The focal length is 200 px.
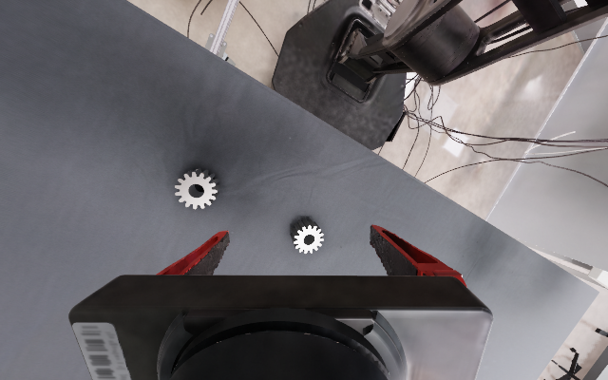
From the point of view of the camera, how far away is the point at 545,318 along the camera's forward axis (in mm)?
538

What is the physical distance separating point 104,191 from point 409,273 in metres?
0.295

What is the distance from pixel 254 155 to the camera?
246mm

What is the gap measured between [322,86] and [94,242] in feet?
2.676

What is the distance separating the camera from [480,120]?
1450 mm

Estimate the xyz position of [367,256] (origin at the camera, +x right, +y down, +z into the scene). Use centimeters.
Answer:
(10.5, 11.1, 32.9)

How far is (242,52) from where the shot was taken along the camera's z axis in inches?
38.47

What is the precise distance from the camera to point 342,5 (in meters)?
0.749

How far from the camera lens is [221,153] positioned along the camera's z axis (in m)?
0.236

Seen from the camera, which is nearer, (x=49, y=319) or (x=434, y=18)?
(x=49, y=319)

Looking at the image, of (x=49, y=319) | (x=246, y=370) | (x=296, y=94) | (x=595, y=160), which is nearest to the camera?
(x=246, y=370)

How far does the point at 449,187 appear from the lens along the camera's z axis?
152.8 cm

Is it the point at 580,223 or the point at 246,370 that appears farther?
the point at 580,223

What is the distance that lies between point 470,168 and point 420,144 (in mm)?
538

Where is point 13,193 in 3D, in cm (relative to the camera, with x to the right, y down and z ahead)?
(-28.7, 0.3, 19.6)

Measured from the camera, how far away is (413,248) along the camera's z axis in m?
0.104

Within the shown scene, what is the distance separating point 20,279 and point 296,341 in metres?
0.358
